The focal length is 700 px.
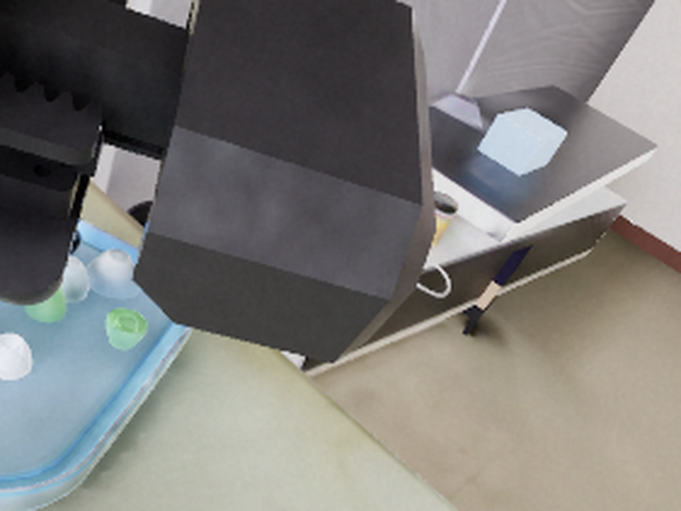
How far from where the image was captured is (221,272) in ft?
0.300

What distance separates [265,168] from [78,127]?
28 millimetres

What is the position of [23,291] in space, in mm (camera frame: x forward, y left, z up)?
(97, 46, -5)

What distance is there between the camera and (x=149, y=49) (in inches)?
3.94

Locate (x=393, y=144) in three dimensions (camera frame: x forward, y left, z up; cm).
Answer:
(10.0, -0.7, 1.4)

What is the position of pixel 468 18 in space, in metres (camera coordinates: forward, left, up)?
(1.985, -0.312, 0.586)

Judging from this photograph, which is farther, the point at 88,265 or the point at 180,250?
the point at 88,265

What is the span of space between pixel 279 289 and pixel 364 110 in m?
0.028

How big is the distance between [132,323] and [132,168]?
1.147 metres

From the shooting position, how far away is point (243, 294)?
0.095 meters

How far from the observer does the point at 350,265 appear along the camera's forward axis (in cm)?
9.3

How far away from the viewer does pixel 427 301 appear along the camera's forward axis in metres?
1.633

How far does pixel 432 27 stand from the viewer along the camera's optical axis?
6.116 feet

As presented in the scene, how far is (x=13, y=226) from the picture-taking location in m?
0.103

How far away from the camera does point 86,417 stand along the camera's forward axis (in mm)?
170

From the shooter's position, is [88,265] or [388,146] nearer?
[388,146]

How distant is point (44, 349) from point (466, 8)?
1.904 meters

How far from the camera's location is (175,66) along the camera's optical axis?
0.329 ft

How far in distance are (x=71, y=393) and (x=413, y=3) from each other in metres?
1.672
